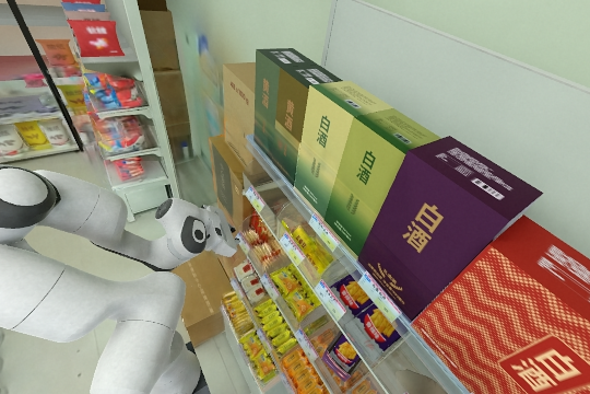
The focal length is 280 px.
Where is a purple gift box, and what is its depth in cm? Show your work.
Location: (405, 239)
Edges: (370, 274), (488, 159)
Size in the image = √((488 − 370)² + (274 − 159)²) = 165 px
True size ≈ 30.6 cm
Depth = focal length × true size / size in the image = 280 × 30.6 / 165 = 51.9 cm
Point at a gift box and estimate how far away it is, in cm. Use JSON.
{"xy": [333, 109], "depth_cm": 52.8}
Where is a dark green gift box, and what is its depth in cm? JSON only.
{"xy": [267, 88], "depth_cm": 71.1}
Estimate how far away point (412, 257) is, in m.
0.474
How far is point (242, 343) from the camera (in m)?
1.396
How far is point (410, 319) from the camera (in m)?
0.528
